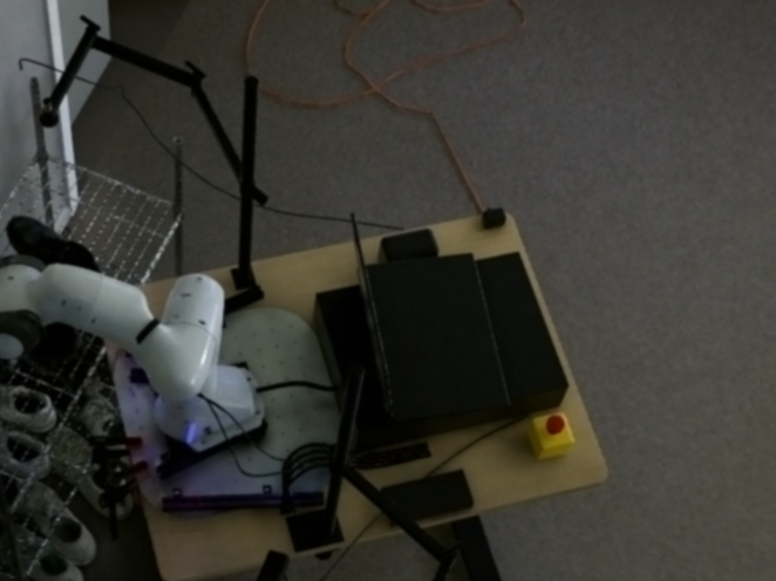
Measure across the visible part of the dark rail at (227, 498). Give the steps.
True size ≈ 24.2 cm
Endpoints: (161, 501), (281, 496)
Size in pixels = √((281 − 161)² + (501 − 496)²) = 120 px
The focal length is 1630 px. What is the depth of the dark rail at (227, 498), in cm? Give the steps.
Depth = focal length × true size ÷ size in pixels = 1630 × 24.2 ÷ 120 = 328.7 cm
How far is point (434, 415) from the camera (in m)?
3.307
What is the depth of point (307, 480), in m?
3.362
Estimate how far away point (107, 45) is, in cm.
334.4
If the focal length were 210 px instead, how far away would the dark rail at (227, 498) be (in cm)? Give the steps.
Depth = focal length × true size ÷ size in pixels = 210 × 24.2 ÷ 120 = 42.4 cm
